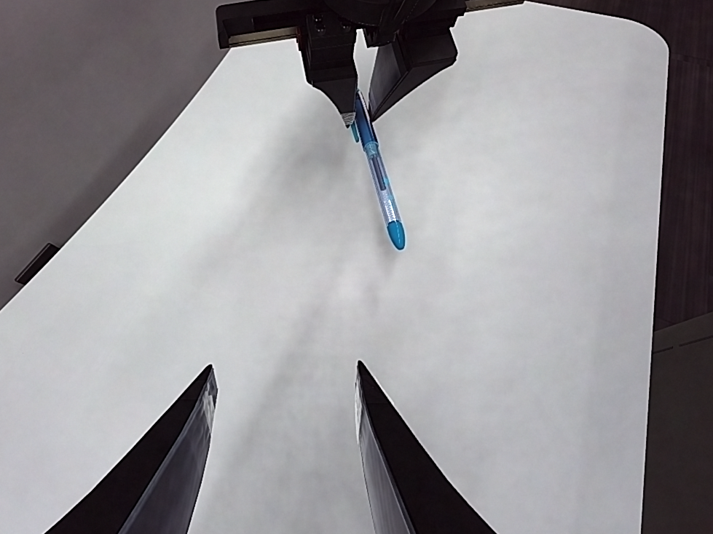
Estimate how far from the lens the spot at pixel 4,379 is.
[A] 4.2 inches
[B] 7.7 inches
[C] 2.3 inches
B
distance from camera to the pen cap at 360,121?
[A] 40.4 inches
[B] 9.8 inches
[C] 19.9 inches
B
Say how far the pen cap at 360,121 is from the spot at pixel 297,4.
[A] 15.3 inches
[B] 3.7 inches
[C] 7.6 inches
B
How far is the spot at pixel 37,505 from me, looking through this camera?
[A] 9.8 inches
[B] 4.6 inches
[C] 6.7 inches
[D] 14.2 inches
C
